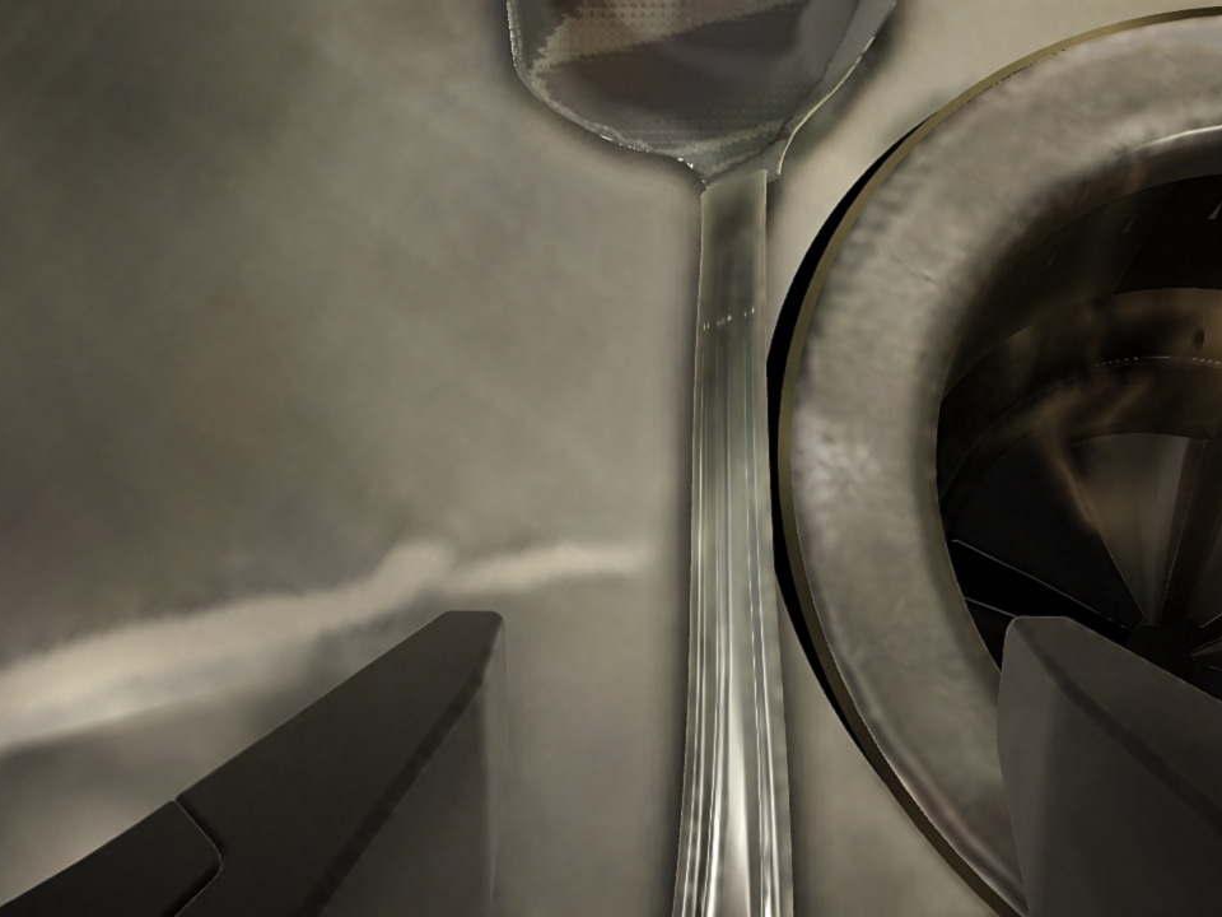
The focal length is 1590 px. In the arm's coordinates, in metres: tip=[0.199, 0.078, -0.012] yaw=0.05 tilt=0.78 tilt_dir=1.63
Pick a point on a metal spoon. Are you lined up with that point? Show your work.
Metal spoon: at (754, 63)
Going straight down, the gripper lands at: (734, 764)
Error right in the image ≈ 0.003 m
Error up in the image ≈ 0.080 m
Image right, in the arm's axes = (cos(yaw), sin(yaw)) = (cos(0.05), sin(0.05)) = (0.999, 0.050)
Image up, in the arm's axes = (-sin(yaw), cos(yaw)) = (-0.050, 0.999)
Move = error right × image right + error up × image up = 0.003 × (0.999, 0.050) + 0.080 × (-0.050, 0.999) = (-0.001, 0.080) m
Target = tip + move = (0.199, 0.078) + (-0.001, 0.080) = (0.198, 0.158) m
Length of the move = √((-0.001)² + 0.080²) = 0.080 m
Lined up (within 0.02 m)? 0.080 ≥ 0.02, so no
